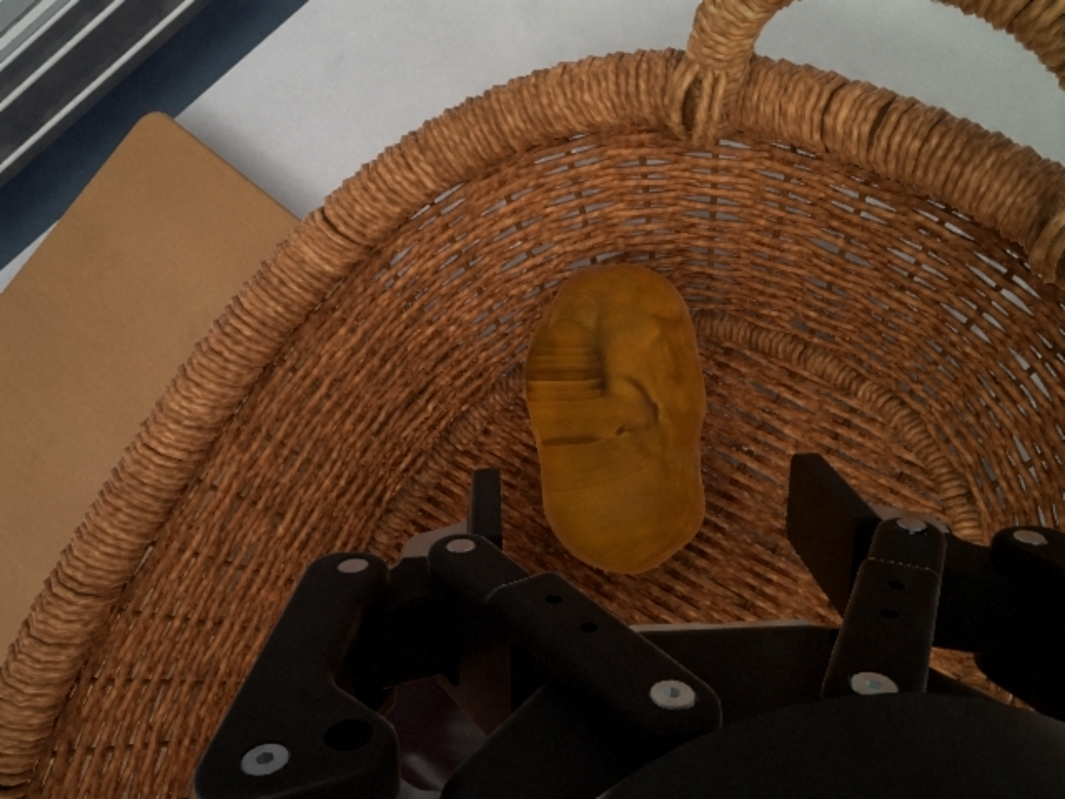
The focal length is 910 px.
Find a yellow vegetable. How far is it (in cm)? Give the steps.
Location: (631, 516)
Edges: (594, 266), (644, 570)
Size in the image = √((644 - 594)² + (570 - 266)²) = 308 px
Actual size ≈ 8.8 cm
Depth = focal length · actual size / size in the image = 910 · 8.8 / 308 = 26.0 cm
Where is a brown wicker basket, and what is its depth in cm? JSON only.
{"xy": [979, 185], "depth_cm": 21.3}
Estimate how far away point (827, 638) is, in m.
0.136
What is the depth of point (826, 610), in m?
0.268
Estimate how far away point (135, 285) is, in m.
0.375
